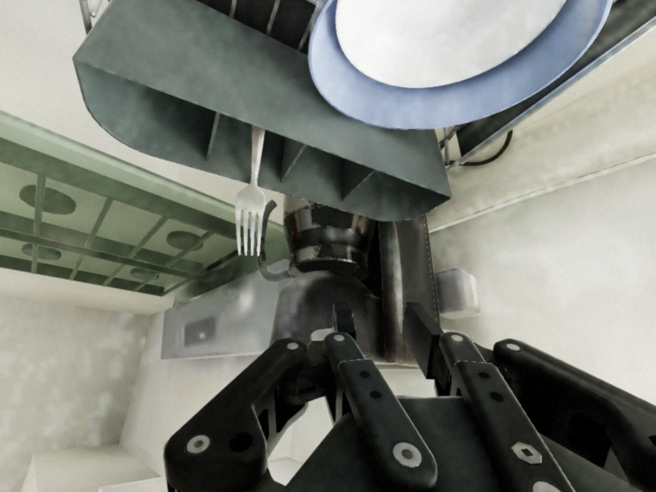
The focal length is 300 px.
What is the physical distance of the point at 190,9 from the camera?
0.231m

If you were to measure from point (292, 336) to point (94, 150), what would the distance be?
435 millimetres

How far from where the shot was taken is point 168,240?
0.703 m

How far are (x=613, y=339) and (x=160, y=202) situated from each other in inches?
26.70

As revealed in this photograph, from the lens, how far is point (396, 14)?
0.775ft

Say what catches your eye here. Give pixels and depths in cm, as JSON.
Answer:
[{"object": "fork", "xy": [254, 200], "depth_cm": 29.1}, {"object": "cutlery holder", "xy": [163, 100], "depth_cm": 26.6}]

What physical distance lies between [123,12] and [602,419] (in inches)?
12.51

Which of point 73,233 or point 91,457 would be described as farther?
point 91,457

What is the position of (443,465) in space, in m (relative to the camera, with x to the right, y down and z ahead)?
(0.026, 0.049, 0.068)

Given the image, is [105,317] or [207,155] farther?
[105,317]

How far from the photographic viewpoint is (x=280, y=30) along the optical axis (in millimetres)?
287

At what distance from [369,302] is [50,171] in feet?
1.701

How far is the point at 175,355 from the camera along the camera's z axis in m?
0.988

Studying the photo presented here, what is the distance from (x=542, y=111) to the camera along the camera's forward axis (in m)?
0.403

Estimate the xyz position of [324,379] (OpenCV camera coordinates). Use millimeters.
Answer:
(-2, 49, 110)

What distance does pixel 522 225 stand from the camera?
1.417ft

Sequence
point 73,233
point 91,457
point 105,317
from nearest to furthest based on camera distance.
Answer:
1. point 73,233
2. point 91,457
3. point 105,317

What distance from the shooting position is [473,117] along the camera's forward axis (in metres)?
0.268
